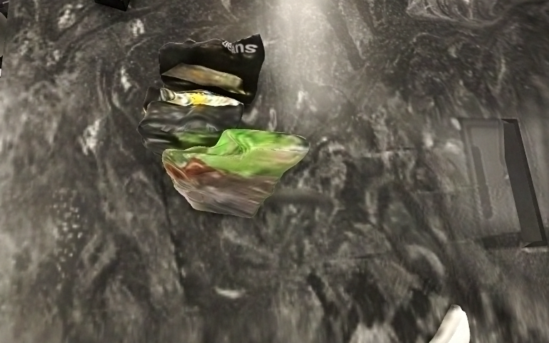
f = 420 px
I want the one farther from the camera, the surface at 256,150 or the surface at 180,47. the surface at 180,47
Please tell me the depth of the snack bag at pixel 241,156 as seen from the camera. 434 mm
Now find how far the snack bag at pixel 241,156 is from the surface at 201,81. 188 mm
Need depth of the surface at 187,105 from the camera. 484 mm
How far does the camera sit from the surface at 201,81? 574 mm
